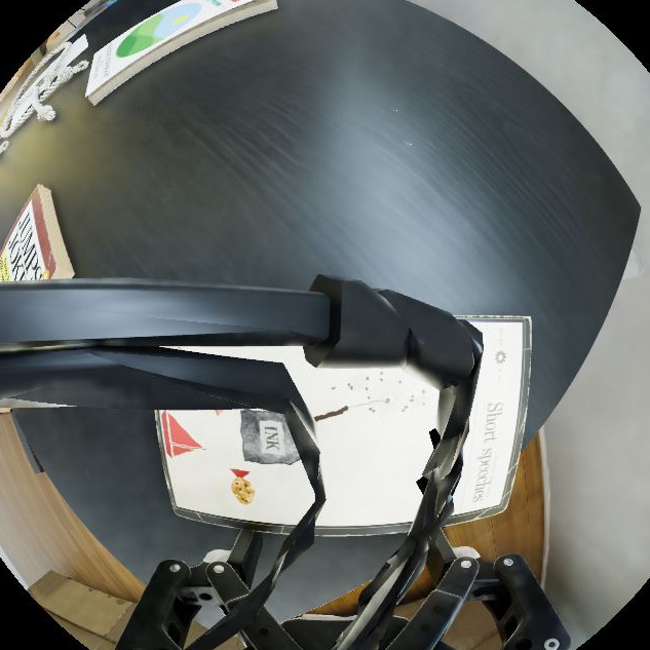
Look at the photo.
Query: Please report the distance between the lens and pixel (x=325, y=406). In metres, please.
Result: 0.108
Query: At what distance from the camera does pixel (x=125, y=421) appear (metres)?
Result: 0.128
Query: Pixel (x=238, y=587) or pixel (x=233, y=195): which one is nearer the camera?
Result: pixel (x=238, y=587)
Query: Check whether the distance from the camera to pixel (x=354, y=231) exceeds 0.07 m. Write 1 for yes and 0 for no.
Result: 1
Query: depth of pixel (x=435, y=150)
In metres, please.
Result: 0.126
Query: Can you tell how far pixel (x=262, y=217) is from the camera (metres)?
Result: 0.127
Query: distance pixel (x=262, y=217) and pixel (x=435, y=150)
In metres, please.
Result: 0.102
